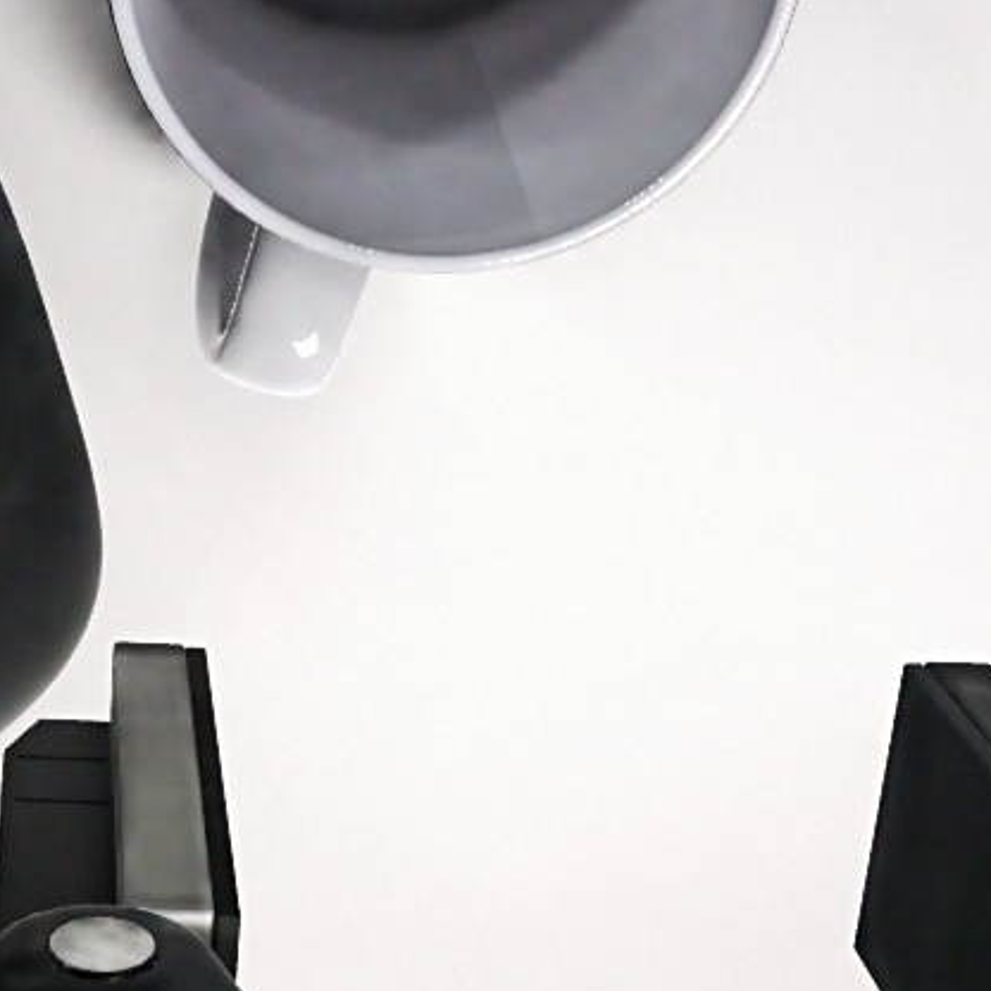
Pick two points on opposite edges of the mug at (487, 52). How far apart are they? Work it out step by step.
Real size ≈ 8.3 cm
Opposite edges: (122, 52), (778, 52)
Size in pixels = 778 - 122 = 656 px
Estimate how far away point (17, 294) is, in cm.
31.0
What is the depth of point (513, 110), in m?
0.36
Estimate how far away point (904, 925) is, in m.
0.16
